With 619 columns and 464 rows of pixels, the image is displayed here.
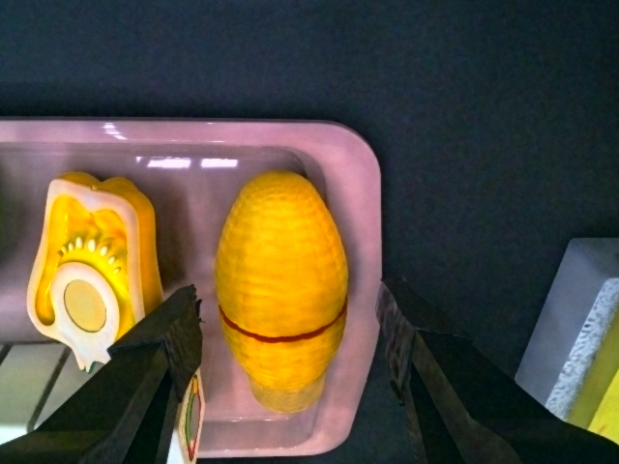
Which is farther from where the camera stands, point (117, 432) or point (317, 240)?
point (317, 240)

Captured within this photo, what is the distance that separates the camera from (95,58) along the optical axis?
0.120 m

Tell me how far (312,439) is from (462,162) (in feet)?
0.416

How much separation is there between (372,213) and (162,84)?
0.068 m

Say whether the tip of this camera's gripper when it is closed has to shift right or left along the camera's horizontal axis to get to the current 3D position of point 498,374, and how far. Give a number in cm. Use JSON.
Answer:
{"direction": "right", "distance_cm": 4.5}

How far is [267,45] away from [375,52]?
28 millimetres

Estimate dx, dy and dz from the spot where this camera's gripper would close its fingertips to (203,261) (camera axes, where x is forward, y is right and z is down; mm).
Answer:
(11, -29, -11)

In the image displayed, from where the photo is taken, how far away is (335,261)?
123 millimetres

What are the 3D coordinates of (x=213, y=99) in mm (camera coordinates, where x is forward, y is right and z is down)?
(128, -26, -36)

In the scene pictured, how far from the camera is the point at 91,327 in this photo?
0.444ft

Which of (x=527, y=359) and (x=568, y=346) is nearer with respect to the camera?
(x=568, y=346)

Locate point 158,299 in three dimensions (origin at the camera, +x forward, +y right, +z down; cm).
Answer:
(13.2, -4.3, 1.9)

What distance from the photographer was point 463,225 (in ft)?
0.507

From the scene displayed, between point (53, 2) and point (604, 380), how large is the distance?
191 mm

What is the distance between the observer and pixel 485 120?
135 millimetres

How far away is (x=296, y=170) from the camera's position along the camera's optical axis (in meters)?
0.138

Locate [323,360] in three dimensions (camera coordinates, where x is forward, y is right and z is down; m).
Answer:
(0.135, 0.004, 0.037)

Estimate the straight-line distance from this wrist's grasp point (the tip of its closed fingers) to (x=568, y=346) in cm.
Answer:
9.3

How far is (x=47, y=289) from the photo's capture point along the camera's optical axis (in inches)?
5.60

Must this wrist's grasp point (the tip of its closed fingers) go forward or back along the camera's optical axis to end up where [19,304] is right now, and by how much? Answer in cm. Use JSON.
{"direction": "forward", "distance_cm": 1.8}

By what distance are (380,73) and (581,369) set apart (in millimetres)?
119

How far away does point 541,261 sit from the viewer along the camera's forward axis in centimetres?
16.4

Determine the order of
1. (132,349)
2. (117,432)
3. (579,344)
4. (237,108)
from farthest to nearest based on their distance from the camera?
(579,344)
(237,108)
(132,349)
(117,432)

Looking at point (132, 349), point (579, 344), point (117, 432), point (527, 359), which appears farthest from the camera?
point (527, 359)

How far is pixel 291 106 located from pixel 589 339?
11.9 cm

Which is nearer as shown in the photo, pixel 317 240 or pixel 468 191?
pixel 317 240

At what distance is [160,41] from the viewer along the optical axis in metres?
0.119
